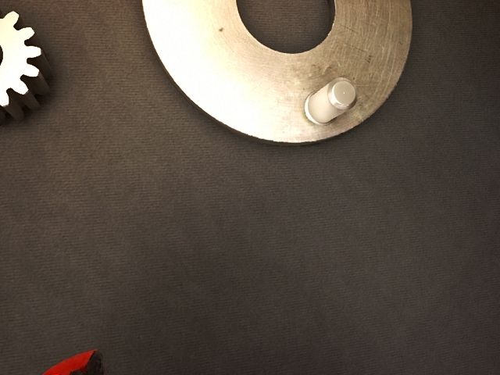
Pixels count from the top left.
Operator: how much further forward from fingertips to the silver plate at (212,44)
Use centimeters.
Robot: That'd be 13.8 centimeters.
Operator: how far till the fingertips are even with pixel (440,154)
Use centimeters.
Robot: About 16.3 centimeters, forward only.
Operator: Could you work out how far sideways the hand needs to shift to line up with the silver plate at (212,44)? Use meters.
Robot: Roughly 0.036 meters to the left.
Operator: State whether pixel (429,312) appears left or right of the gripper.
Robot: Right!
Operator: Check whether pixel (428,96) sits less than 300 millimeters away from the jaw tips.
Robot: yes
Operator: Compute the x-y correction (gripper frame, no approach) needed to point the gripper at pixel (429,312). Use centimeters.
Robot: Go 7.3 centimeters to the right and 6.0 centimeters down.
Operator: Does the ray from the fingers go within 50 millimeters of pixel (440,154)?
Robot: no
